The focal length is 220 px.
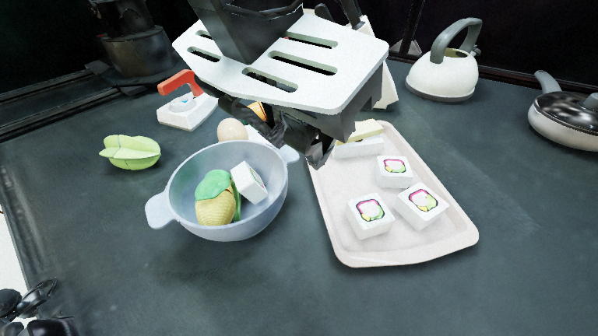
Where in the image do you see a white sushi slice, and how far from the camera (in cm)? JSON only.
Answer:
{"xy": [368, 214], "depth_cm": 22.0}

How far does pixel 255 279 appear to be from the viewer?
0.663ft

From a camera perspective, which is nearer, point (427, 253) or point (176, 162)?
point (427, 253)

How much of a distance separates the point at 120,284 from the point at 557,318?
0.377 meters

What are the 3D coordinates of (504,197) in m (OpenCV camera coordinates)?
(0.246, 0.035, 0.258)

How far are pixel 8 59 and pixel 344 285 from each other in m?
0.766

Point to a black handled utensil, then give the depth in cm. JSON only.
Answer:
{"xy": [346, 4], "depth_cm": 30.2}

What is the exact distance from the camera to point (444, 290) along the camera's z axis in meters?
0.191

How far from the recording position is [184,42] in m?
0.154

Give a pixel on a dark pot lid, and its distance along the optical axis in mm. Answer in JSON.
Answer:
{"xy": [571, 109], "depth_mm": 303}

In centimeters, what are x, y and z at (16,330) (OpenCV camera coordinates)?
(-21.3, 12.3, 16.3)

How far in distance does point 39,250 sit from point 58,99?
0.425 metres

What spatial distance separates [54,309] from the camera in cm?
19.0

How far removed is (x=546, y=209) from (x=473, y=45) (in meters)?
0.322

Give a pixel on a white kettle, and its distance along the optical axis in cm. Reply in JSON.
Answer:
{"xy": [459, 76], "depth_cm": 38.4}

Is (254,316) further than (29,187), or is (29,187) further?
(29,187)

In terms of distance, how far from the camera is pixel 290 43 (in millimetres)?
115

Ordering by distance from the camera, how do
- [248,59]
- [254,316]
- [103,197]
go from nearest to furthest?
1. [248,59]
2. [254,316]
3. [103,197]

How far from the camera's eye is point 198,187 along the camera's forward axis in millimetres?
222

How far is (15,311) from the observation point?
182mm

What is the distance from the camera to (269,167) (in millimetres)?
268
